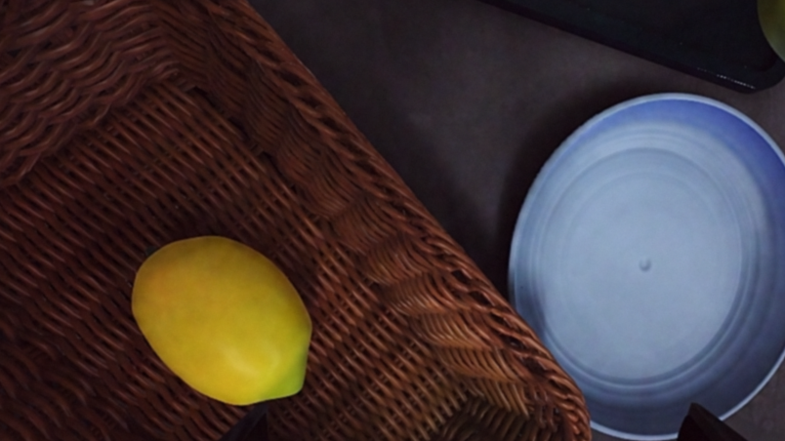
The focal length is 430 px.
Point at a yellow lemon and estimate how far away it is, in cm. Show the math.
Position in the image: (205, 336)
Endpoints: (209, 396), (233, 240)
Size in the image = sqrt((233 - 209)^2 + (396 - 240)^2) = 158 px
Actual size: about 6.0 cm
Distance = focal length * actual size / size in the image = 430 * 6.0 / 158 = 16.3 cm
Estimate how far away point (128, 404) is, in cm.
20.0
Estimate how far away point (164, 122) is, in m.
0.197
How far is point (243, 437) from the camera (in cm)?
7.7
